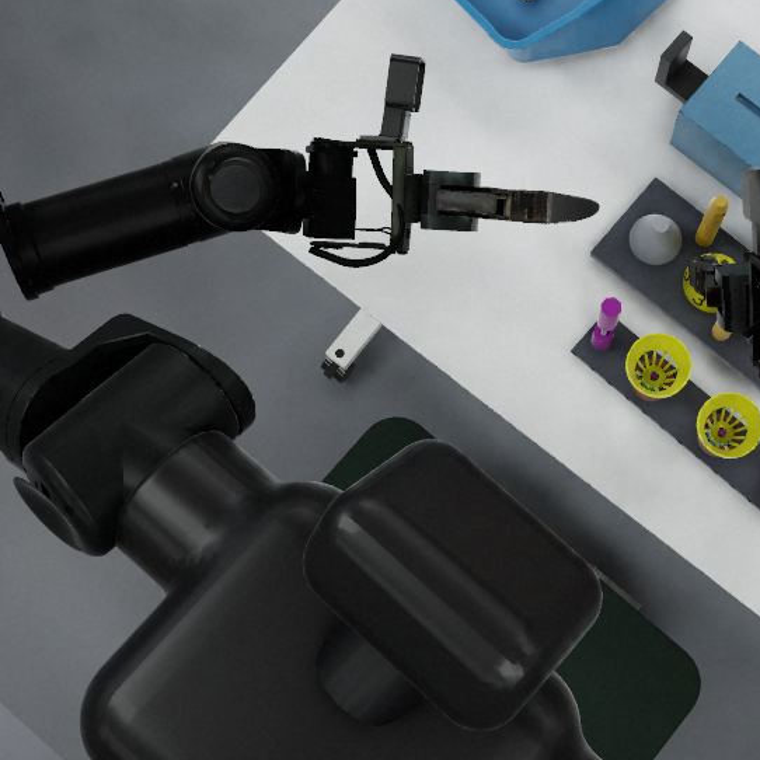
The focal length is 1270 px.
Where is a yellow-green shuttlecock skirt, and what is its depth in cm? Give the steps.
Location: (749, 412)
Endpoints: (729, 392), (729, 458)
Size in pixels = 458 - 392 = 66 px
Real size ≈ 6.6 cm
Depth = focal length * real size / size in pixels = 1270 * 6.6 / 66 = 127.0 cm
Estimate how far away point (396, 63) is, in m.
1.119
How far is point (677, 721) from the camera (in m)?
1.746
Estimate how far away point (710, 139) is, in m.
1.354
